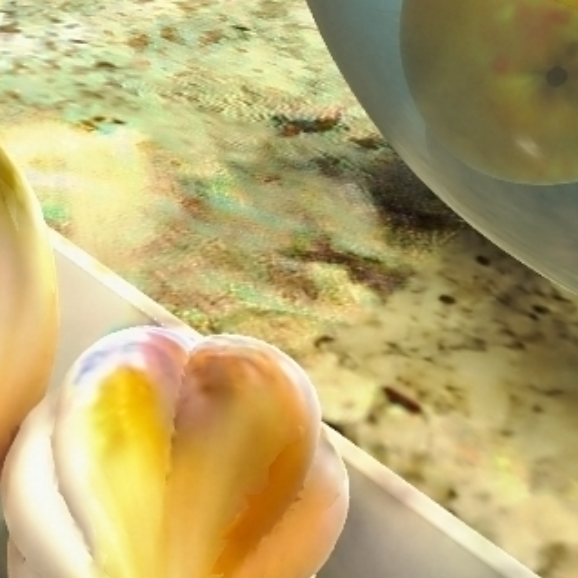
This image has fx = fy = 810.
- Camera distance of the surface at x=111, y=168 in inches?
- around 9.9in
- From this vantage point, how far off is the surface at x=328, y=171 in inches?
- around 10.6in
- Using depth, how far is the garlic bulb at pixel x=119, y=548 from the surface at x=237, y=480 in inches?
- around 0.7in
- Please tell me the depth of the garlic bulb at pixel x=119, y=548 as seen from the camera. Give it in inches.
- around 3.6in
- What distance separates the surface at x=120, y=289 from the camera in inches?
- around 6.3in
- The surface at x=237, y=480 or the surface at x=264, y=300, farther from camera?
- the surface at x=264, y=300
